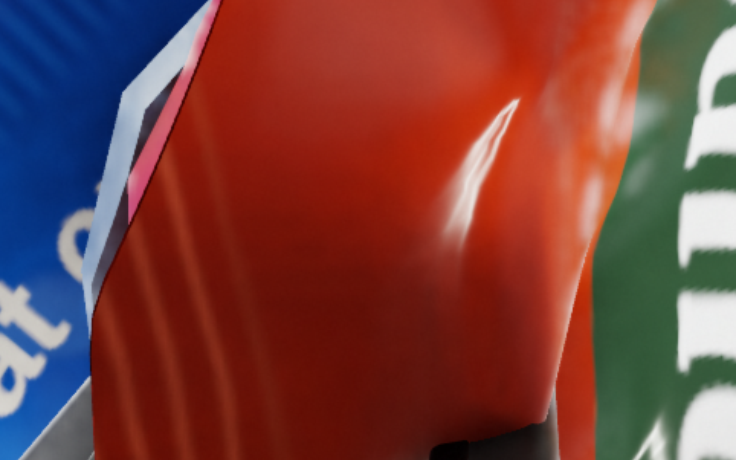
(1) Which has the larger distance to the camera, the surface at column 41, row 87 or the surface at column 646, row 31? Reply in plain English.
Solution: Of the surface at column 41, row 87 and the surface at column 646, row 31, the camera is farther from the surface at column 41, row 87.
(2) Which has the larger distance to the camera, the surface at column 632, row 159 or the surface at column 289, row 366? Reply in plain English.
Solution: Of the surface at column 632, row 159 and the surface at column 289, row 366, the camera is farther from the surface at column 632, row 159.
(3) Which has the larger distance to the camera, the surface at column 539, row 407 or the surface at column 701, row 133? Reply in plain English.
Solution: Of the surface at column 539, row 407 and the surface at column 701, row 133, the camera is farther from the surface at column 701, row 133.
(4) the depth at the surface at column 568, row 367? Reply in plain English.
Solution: The depth of the surface at column 568, row 367 is 8.5 centimeters.
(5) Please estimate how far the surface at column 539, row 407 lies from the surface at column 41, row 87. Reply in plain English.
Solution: The distance separating the surface at column 539, row 407 and the surface at column 41, row 87 is roughly 8.3 centimeters.
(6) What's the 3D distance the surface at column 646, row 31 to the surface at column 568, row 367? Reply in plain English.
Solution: As the crow flies, the surface at column 646, row 31 to the surface at column 568, row 367 is 2.6 centimeters.
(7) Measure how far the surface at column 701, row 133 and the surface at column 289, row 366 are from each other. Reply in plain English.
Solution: The segment joining the surface at column 701, row 133 and the surface at column 289, row 366 has a length of 4.5 centimeters.
